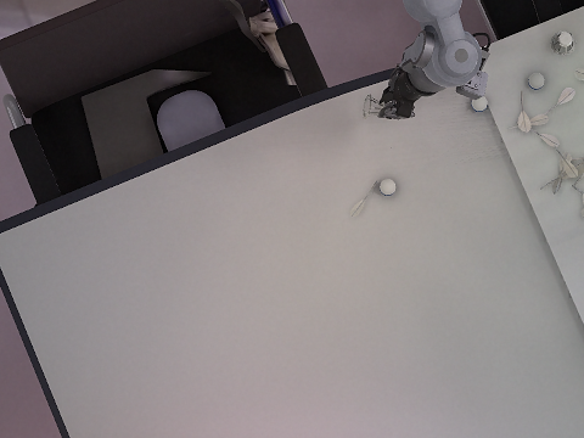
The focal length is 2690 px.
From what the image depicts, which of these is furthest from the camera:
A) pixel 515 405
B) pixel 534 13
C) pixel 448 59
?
pixel 534 13

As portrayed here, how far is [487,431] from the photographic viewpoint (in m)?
4.453

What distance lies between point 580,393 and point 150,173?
0.810 m

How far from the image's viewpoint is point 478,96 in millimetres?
4296

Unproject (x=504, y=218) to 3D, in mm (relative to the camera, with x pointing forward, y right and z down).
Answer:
(4517, 357, -1)

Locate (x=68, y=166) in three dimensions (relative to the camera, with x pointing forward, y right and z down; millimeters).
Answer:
(4810, -399, -95)

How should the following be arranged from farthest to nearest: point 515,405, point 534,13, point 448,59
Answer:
point 534,13
point 515,405
point 448,59

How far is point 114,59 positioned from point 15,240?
0.404 m

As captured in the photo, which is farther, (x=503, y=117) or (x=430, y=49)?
(x=503, y=117)

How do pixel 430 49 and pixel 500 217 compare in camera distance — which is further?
pixel 500 217

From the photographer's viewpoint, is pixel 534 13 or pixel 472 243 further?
pixel 534 13

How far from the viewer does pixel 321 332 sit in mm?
4483

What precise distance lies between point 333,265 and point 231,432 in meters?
0.327

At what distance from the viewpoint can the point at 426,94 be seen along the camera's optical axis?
14.119 feet

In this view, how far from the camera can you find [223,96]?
15.852ft

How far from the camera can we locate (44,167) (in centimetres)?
460.0

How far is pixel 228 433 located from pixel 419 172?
54.6cm

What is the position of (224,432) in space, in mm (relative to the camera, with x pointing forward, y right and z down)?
(4454, -112, 354)

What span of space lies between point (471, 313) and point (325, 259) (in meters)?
0.260

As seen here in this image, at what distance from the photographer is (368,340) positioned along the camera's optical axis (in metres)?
4.481

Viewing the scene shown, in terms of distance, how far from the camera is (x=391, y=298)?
4.493 metres

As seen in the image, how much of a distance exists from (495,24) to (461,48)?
70.7cm

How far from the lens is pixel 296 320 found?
4.486m
